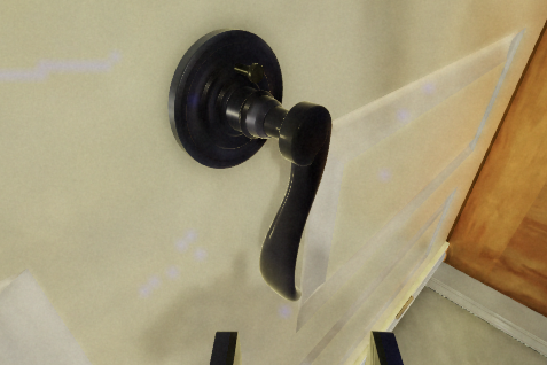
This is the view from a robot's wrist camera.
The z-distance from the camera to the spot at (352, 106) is 250 mm.
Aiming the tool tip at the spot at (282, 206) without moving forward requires 8 mm left and 24 mm up.
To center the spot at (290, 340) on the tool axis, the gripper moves 2 mm left and 225 mm down.
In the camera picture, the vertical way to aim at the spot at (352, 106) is up.
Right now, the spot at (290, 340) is 285 mm from the gripper tips.
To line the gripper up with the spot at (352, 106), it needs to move 44 mm right.
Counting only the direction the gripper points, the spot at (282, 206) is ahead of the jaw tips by 56 mm.
